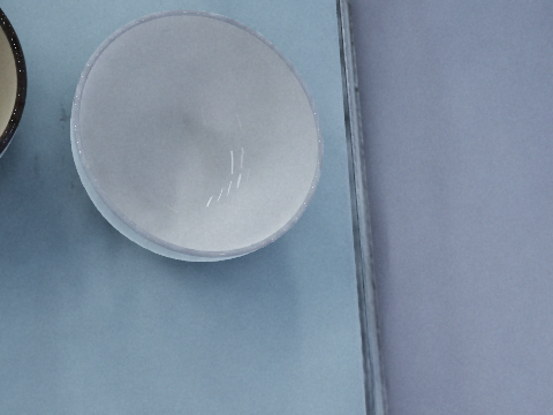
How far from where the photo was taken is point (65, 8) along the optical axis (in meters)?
0.32

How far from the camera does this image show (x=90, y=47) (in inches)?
12.62

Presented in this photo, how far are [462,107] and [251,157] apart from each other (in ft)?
0.42

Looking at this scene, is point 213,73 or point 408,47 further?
point 408,47

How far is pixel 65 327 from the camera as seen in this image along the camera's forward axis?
28.1 centimetres

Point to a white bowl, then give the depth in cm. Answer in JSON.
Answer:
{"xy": [210, 155], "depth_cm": 32.5}

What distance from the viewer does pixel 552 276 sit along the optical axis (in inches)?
11.35

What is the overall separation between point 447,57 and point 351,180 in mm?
114

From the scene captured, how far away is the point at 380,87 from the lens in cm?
42.9

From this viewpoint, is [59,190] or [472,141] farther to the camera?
[472,141]

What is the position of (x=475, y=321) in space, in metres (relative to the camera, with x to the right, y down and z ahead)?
(0.109, 0.062, 0.332)

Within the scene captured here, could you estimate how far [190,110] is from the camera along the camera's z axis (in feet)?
1.05

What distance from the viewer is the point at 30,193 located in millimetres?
289

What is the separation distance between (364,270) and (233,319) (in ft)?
0.43

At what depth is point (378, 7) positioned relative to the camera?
0.44 metres

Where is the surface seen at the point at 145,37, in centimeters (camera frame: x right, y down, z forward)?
(-6.3, -8.1, 28.0)

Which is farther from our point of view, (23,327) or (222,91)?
(222,91)

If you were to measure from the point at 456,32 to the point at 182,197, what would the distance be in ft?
0.63
